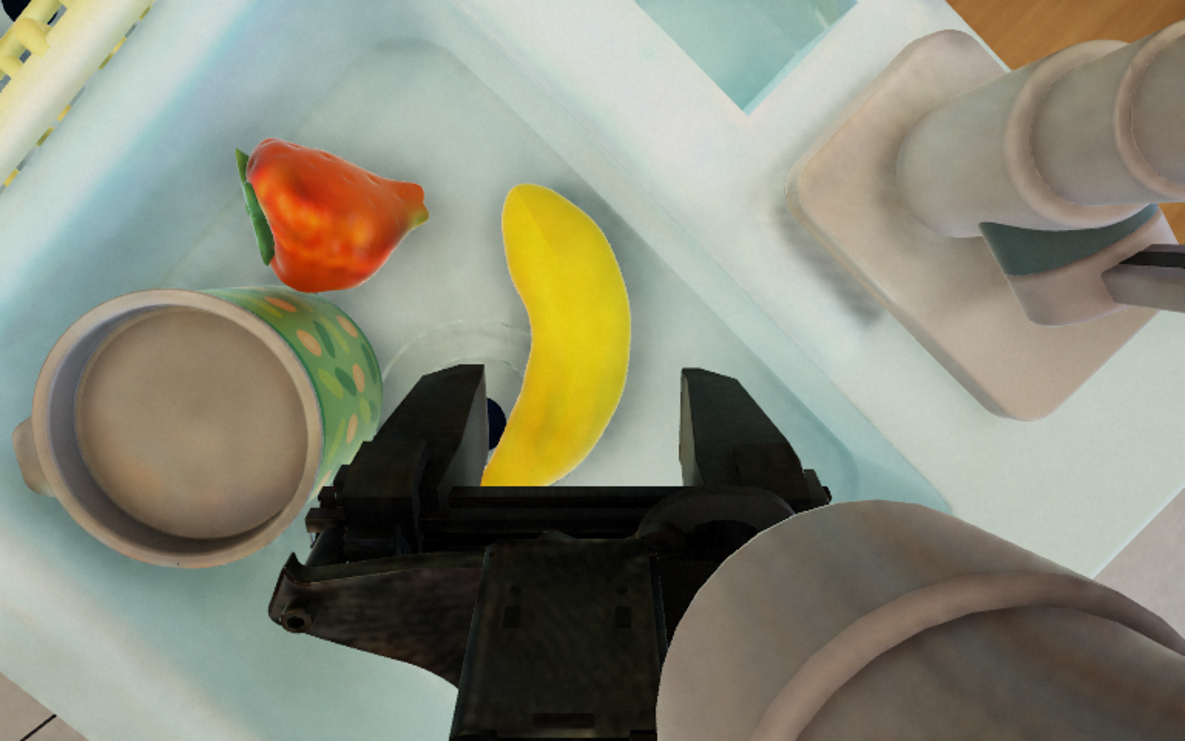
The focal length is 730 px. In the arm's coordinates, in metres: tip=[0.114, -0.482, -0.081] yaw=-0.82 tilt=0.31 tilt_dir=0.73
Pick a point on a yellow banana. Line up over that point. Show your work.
Yellow banana: at (546, 423)
Going straight down, the gripper lands at: (584, 396)
Gap right in the image: about -0.010 m
Gap up in the image: about -0.007 m
Image right, in the arm's axes = (cos(yaw), sin(yaw)) = (cos(-0.82), sin(-0.82)) = (0.682, -0.731)
Image up, in the arm's axes = (-sin(yaw), cos(yaw)) = (0.731, 0.682)
Move = gap right * image right + gap up * image up = -0.010 * (0.682, -0.731) + (-0.007) * (0.731, 0.682) = (-0.012, 0.003) m
Goal = tip + move = (0.114, -0.482) + (-0.012, 0.003) = (0.102, -0.479) m
Length of the move = sqrt((-0.012)^2 + 0.003^2) = 0.012 m
Lined up already (within 0.02 m)? 0.012 < 0.02, so yes
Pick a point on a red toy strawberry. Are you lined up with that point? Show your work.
Red toy strawberry: at (340, 247)
Going straight down, the gripper lands at: (584, 396)
Gap right in the image: about -0.061 m
Gap up in the image: about 0.039 m
Image right, in the arm's axes = (cos(yaw), sin(yaw)) = (cos(-0.82), sin(-0.82)) = (0.682, -0.731)
Image up, in the arm's axes = (-sin(yaw), cos(yaw)) = (0.731, 0.682)
Move = gap right * image right + gap up * image up = -0.061 * (0.682, -0.731) + 0.039 * (0.731, 0.682) = (-0.013, 0.071) m
Goal = tip + move = (0.114, -0.482) + (-0.013, 0.071) = (0.101, -0.411) m
Length of the move = sqrt((-0.013)^2 + 0.071^2) = 0.072 m
Lined up (within 0.02 m)? 0.072 >= 0.02, so no
